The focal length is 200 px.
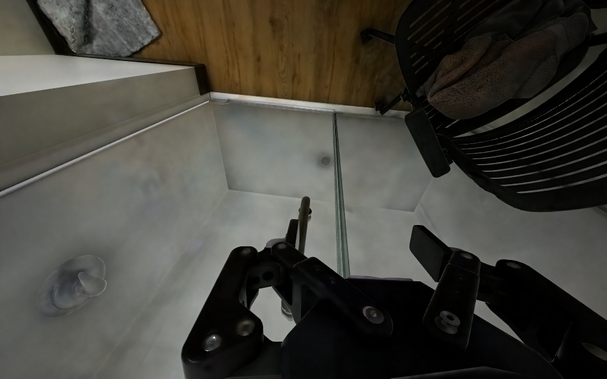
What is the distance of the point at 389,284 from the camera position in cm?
8.7

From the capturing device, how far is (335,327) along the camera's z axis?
2.64 inches

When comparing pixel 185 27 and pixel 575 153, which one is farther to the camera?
pixel 185 27

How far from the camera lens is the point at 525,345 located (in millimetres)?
64

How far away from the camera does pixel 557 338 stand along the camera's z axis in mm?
81

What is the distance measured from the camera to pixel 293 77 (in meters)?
1.13

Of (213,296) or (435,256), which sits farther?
(435,256)

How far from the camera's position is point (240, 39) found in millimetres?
1057

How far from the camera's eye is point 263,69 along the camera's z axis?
112.6 centimetres

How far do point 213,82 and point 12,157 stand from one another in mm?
939

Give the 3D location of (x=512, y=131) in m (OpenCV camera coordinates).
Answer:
(0.621, -0.172, 0.588)

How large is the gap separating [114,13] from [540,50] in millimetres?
1778

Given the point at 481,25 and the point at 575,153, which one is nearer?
the point at 575,153

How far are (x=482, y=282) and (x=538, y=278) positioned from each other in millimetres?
20

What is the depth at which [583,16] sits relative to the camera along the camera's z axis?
48.8cm

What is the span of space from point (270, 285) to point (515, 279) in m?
0.12

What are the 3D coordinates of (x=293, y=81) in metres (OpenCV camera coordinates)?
(-0.060, -0.626, 1.145)
